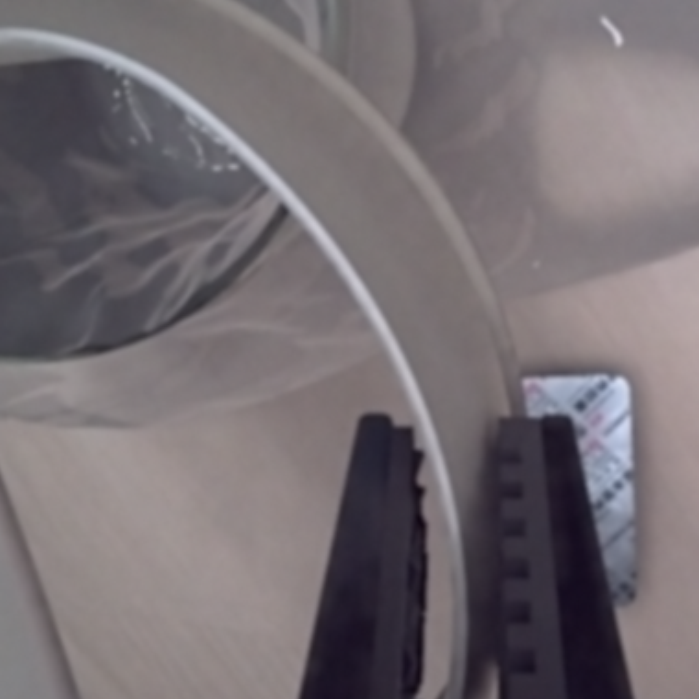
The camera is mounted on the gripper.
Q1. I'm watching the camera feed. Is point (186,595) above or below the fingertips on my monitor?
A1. below

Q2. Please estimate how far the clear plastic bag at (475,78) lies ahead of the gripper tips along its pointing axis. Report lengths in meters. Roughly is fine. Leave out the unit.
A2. 0.14

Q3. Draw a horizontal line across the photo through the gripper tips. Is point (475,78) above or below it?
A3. above

